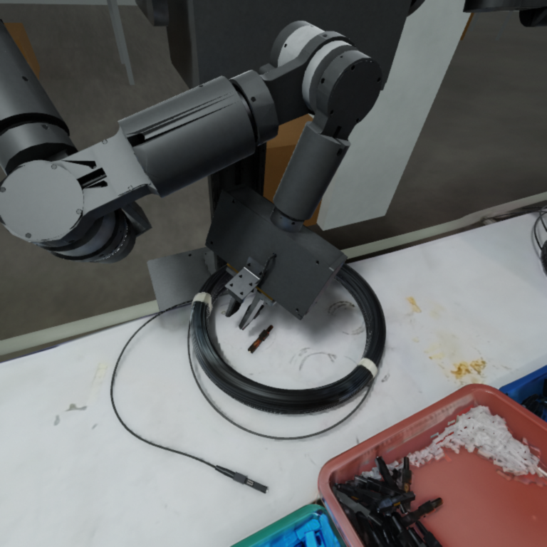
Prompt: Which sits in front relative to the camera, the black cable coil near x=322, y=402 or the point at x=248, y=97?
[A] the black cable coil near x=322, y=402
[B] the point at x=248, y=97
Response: B

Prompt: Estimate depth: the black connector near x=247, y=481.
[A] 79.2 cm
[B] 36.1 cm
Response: B

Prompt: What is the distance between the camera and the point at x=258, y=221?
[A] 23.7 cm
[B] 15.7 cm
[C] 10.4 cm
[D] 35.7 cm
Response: D

